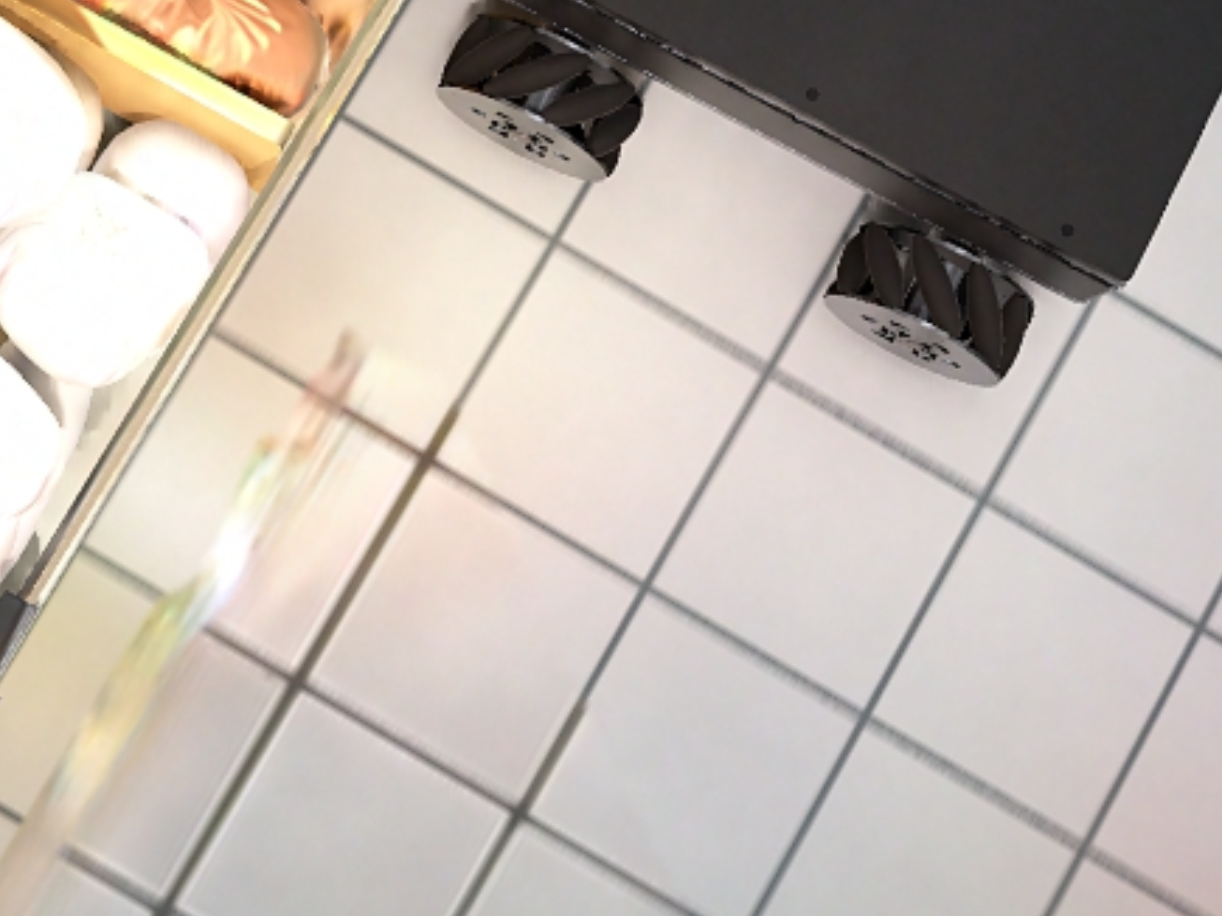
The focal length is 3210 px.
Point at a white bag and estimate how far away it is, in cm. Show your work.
Location: (77, 293)
Edge pixels: (18, 348), (158, 208)
Span in pixels = sqrt((158 - 18)^2 + (348 - 208)^2) = 198 px
True span ≈ 11.0 cm
Distance = focal length * true span / span in pixels = 3210 * 11.0 / 198 = 178.3 cm
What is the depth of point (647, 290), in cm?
266.6
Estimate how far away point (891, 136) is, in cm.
243.0
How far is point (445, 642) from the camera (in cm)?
260.6
